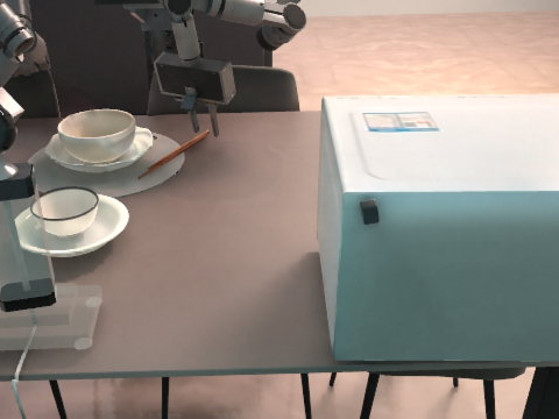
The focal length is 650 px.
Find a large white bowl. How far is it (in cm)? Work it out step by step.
Position in the image: (93, 130)
Opposite edges: (59, 137), (133, 137)
Size in pixels = 133 − 59 = 74 px
True size ≈ 14.8 cm
Depth = focal length × true size ÷ size in pixels = 650 × 14.8 ÷ 74 = 130.0 cm
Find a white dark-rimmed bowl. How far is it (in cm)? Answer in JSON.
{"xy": [69, 205], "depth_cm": 117.9}
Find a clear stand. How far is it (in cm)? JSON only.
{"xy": [0, 313], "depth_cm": 89.4}
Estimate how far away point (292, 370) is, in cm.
86.4
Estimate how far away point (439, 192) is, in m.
0.710
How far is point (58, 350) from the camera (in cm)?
89.9
